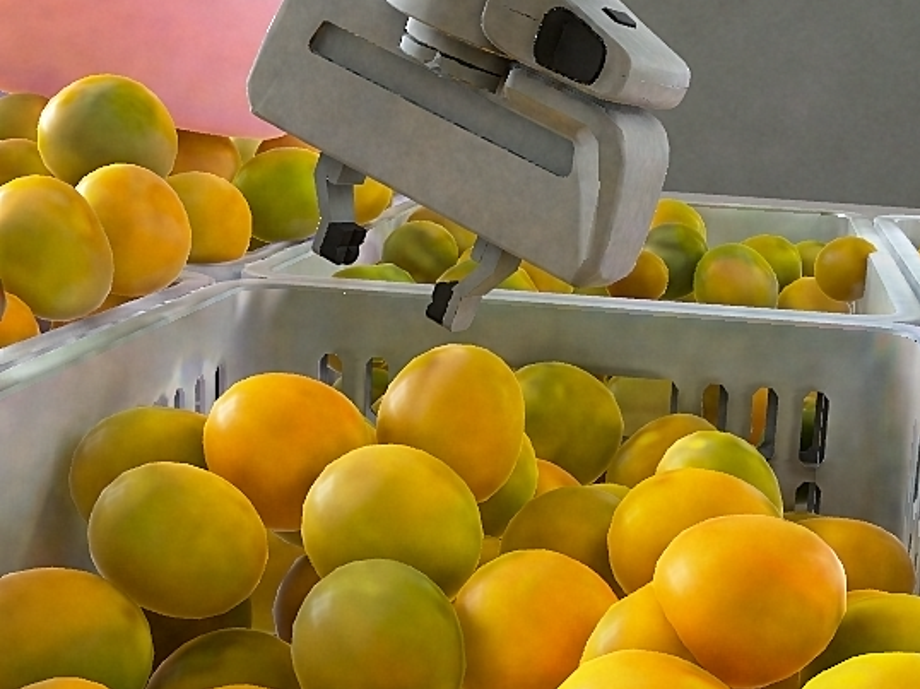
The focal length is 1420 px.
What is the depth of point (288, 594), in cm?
54.2
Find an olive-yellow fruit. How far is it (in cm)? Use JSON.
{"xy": [139, 518], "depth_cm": 44.8}
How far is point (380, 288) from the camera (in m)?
0.695
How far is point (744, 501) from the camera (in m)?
0.468
